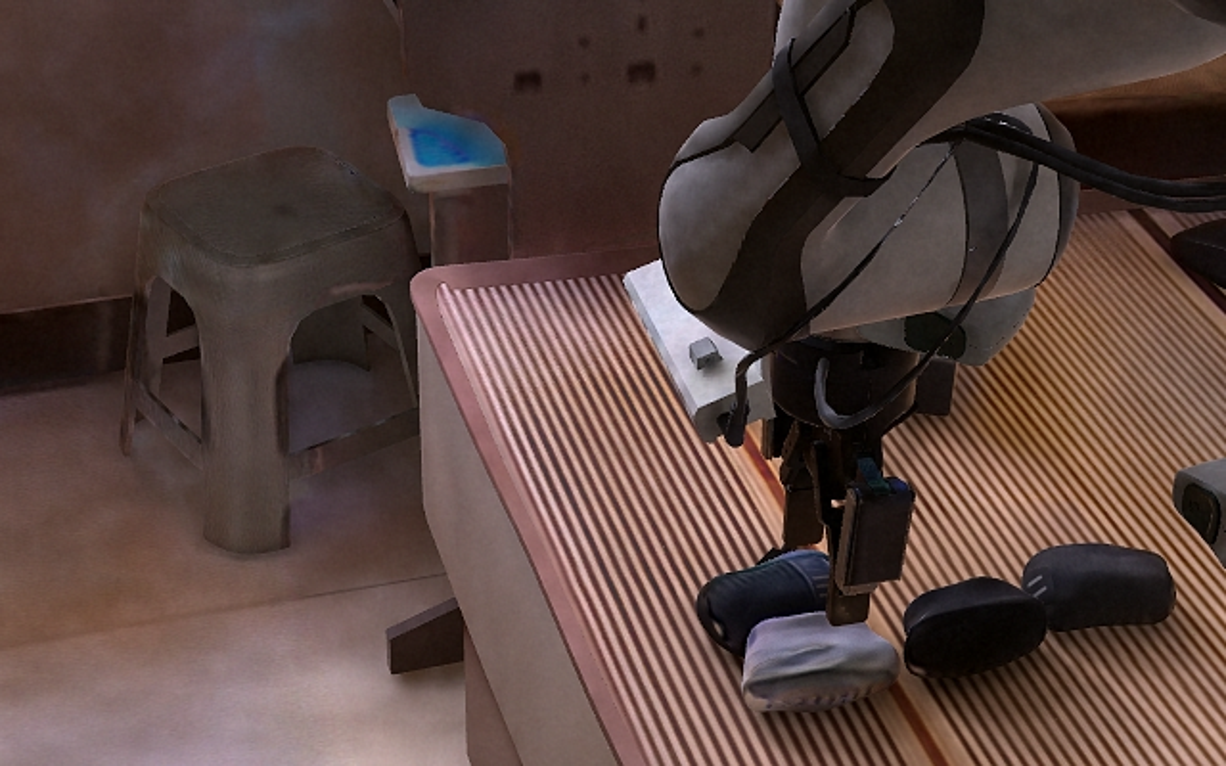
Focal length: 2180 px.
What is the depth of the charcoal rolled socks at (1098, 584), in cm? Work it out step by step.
True span ≈ 4.9 cm
Edge pixels: (1095, 541), (1101, 625)
Span in the image = √((1101 - 1095)² + (625 - 541)²) = 84 px
Distance from the camera = focal length × true span / span in the image = 2180 × 4.9 / 84 = 127.2 cm
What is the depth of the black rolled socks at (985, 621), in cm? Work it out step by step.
True span ≈ 8.6 cm
Edge pixels: (904, 646), (1043, 605)
Span in the image = √((1043 - 904)² + (646 - 605)²) = 145 px
Distance from the camera = focal length × true span / span in the image = 2180 × 8.6 / 145 = 129.3 cm
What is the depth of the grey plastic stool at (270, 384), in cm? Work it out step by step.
True span ≈ 39.2 cm
Edge pixels: (270, 151), (270, 551)
Span in the image = 551 - 151 = 400 px
Distance from the camera = focal length × true span / span in the image = 2180 × 39.2 / 400 = 213.6 cm
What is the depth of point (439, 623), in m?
1.921
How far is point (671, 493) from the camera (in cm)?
137.9
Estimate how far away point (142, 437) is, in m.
2.245
